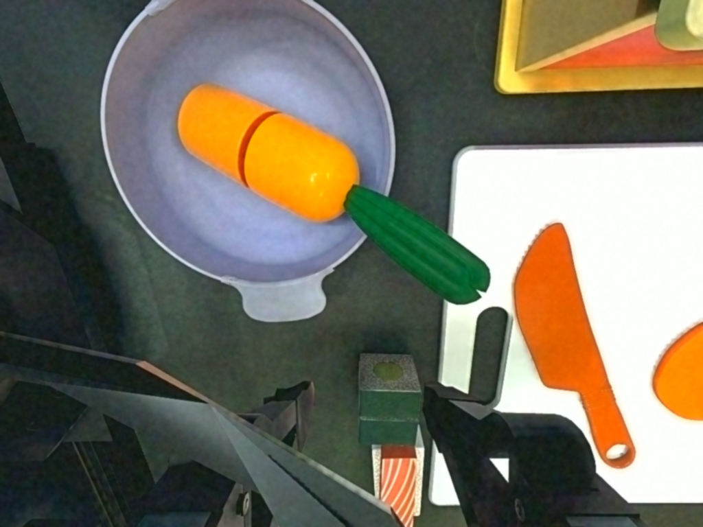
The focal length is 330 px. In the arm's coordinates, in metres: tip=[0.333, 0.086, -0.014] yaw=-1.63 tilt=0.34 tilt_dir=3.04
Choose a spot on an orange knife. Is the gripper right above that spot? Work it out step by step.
Orange knife: pixel (557, 309)
Going straight down, the gripper lands at: (365, 327)
Gap right in the image ≈ 0.117 m
Gap up in the image ≈ 0.020 m
Image right, in the arm's axes = (cos(yaw), sin(yaw)) = (cos(-1.63), sin(-1.63)) = (-0.059, -0.998)
Image up, in the arm's axes = (-sin(yaw), cos(yaw)) = (0.998, -0.059)
Move = gap right × image right + gap up × image up = 0.117 × (-0.059, -0.998) + 0.020 × (0.998, -0.059) = (0.013, -0.118) m
Goal = tip + move = (0.333, 0.086) + (0.013, -0.118) = (0.346, -0.032) m
Length of the move = √(0.013² + (-0.118)²) = 0.119 m
Lined up (within 0.02 m)? 0.119 ≥ 0.02, so no
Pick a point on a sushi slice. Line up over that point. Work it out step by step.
Sushi slice: pixel (398, 390)
Going straight down, the gripper lands at: (365, 327)
Gap right in the image ≈ 0.019 m
Gap up in the image ≈ -0.021 m
Image right, in the arm's axes = (cos(yaw), sin(yaw)) = (cos(-1.63), sin(-1.63)) = (-0.059, -0.998)
Image up, in the arm's axes = (-sin(yaw), cos(yaw)) = (0.998, -0.059)
Move = gap right × image right + gap up × image up = 0.019 × (-0.059, -0.998) + (-0.021) × (0.998, -0.059) = (-0.022, -0.018) m
Goal = tip + move = (0.333, 0.086) + (-0.022, -0.018) = (0.311, 0.068) m
Length of the move = √((-0.022)² + (-0.018)²) = 0.028 m
Lined up already (within 0.02 m)? 0.028 ≥ 0.02, so no
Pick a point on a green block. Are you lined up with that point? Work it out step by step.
Green block: pixel (375, 433)
Going straight down, the gripper lands at: (365, 327)
Gap right in the image ≈ 0.006 m
Gap up in the image ≈ -0.054 m
Image right, in the arm's axes = (cos(yaw), sin(yaw)) = (cos(-1.63), sin(-1.63)) = (-0.059, -0.998)
Image up, in the arm's axes = (-sin(yaw), cos(yaw)) = (0.998, -0.059)
Move = gap right × image right + gap up × image up = 0.006 × (-0.059, -0.998) + (-0.054) × (0.998, -0.059) = (-0.054, -0.003) m
Goal = tip + move = (0.333, 0.086) + (-0.054, -0.003) = (0.279, 0.083) m
Length of the move = √((-0.054)² + (-0.003)²) = 0.054 m
Lined up (within 0.02 m)? 0.054 ≥ 0.02, so no
